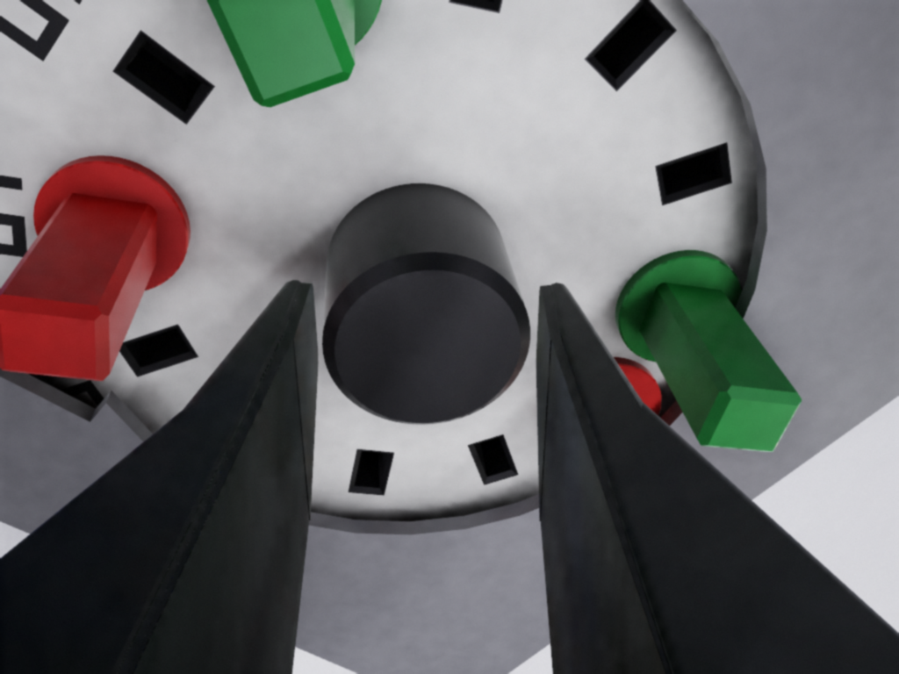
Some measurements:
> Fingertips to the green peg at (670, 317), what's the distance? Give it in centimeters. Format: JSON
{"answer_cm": 6.4}
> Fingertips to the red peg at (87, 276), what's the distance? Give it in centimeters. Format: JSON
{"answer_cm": 5.3}
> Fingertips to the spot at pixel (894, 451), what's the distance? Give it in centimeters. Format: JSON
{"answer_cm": 20.3}
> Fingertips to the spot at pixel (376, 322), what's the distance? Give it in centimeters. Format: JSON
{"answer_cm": 2.5}
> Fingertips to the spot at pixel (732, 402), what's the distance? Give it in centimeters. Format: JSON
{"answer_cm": 5.5}
